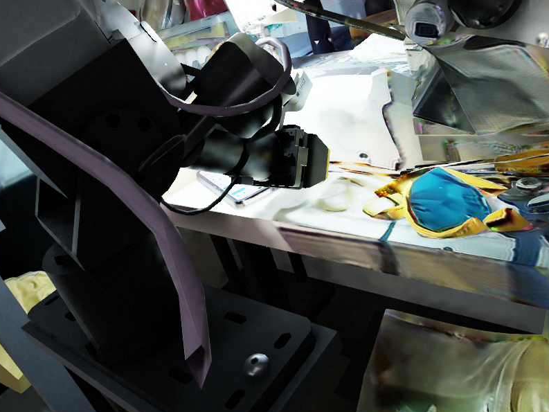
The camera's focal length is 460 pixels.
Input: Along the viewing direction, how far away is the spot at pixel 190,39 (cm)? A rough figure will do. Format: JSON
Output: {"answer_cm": 105}
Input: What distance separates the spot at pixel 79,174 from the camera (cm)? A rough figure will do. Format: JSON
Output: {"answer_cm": 19}
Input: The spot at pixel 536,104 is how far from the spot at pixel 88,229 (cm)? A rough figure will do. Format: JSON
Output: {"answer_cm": 39}
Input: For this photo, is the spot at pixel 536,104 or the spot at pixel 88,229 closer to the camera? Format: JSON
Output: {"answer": "spot at pixel 88,229"}
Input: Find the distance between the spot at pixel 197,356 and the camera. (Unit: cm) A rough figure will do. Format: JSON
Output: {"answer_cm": 14}
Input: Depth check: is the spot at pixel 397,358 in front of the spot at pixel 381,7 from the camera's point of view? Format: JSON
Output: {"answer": true}
